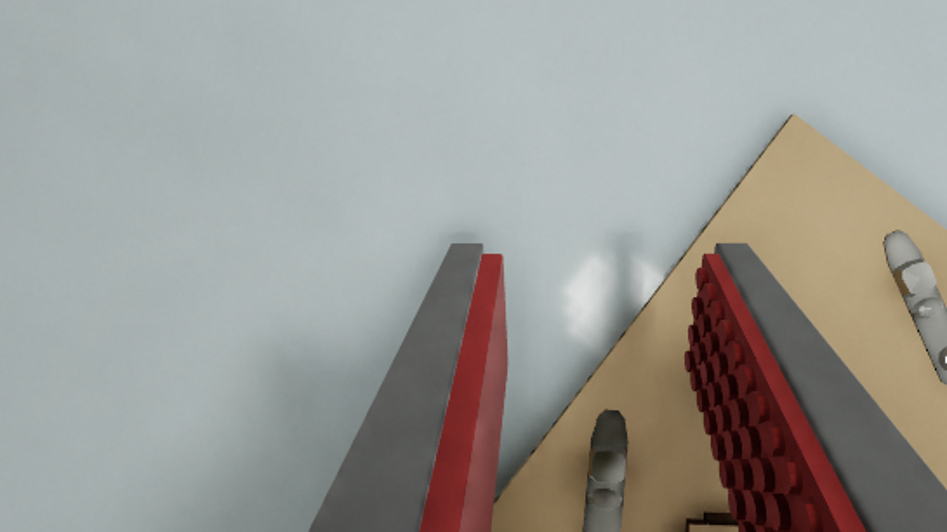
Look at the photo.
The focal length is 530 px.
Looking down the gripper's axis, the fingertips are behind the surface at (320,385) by 0.029 metres.
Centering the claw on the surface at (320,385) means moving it 0.061 metres left and 0.042 metres down.
